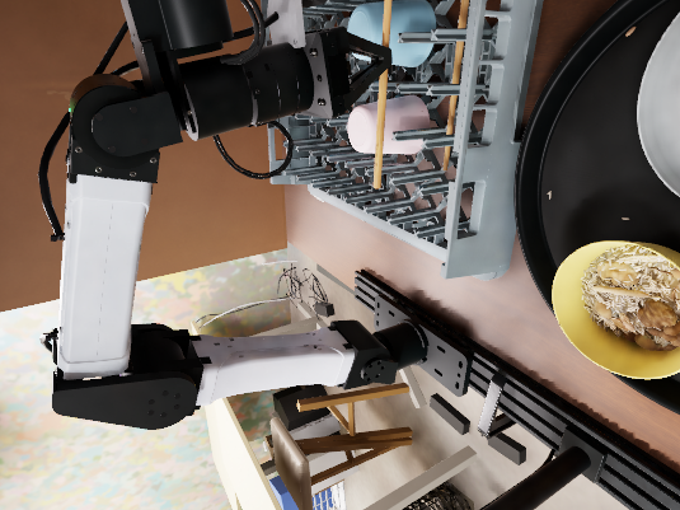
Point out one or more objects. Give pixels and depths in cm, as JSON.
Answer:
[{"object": "yellow bowl", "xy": [592, 342], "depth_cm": 41.0}, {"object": "wooden chopstick", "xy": [384, 79], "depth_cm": 41.8}]

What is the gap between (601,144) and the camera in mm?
398

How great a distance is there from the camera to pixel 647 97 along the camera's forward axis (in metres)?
0.346

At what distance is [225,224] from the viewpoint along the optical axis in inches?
39.45

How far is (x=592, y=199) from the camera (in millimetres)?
414

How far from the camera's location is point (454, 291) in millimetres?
610

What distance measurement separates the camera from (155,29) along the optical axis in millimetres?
283

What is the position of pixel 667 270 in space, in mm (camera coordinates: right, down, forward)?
(272, 13, 364)

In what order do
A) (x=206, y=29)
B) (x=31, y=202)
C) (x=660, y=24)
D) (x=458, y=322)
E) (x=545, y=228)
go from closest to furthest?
(x=206, y=29) < (x=660, y=24) < (x=545, y=228) < (x=458, y=322) < (x=31, y=202)

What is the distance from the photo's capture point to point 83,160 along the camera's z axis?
0.924ft

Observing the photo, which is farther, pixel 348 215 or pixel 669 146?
pixel 348 215

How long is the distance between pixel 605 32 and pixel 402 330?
1.341 ft

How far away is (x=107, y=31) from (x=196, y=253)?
0.475 meters

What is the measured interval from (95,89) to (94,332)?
0.194 meters

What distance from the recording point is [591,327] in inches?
16.51

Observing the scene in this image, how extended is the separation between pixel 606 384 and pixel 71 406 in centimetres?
50.8

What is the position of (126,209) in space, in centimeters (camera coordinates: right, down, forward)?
(-16.1, -3.4, 31.2)
